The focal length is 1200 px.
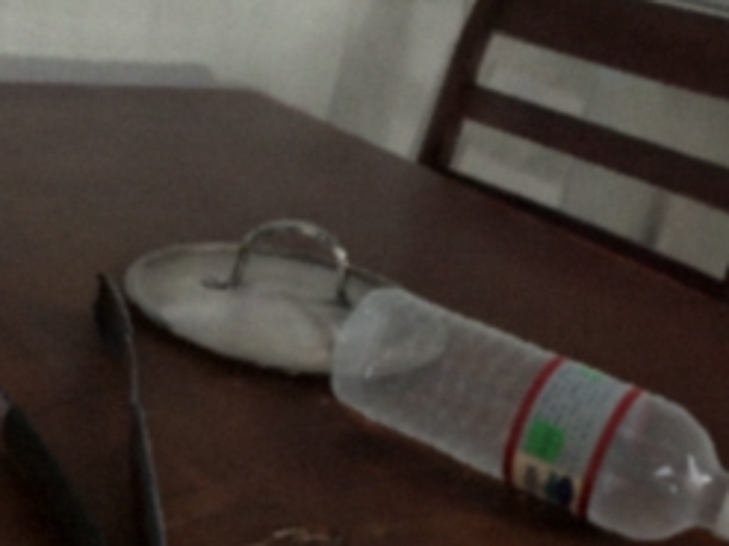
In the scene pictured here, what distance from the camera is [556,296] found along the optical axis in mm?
855

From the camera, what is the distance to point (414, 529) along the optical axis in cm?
51.9

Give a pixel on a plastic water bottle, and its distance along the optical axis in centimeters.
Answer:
(553, 455), 53.6 centimeters

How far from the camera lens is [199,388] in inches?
23.63

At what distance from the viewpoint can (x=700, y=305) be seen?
2.963ft

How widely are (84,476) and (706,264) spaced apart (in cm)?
124.9

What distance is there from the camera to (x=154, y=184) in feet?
3.006

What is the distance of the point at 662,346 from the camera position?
80.2 cm

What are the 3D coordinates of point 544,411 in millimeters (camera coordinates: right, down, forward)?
(76, 60, 539)

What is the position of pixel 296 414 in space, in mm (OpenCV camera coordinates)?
(-35, 70, 596)

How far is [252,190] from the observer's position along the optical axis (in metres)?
0.954

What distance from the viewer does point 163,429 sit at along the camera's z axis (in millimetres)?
552
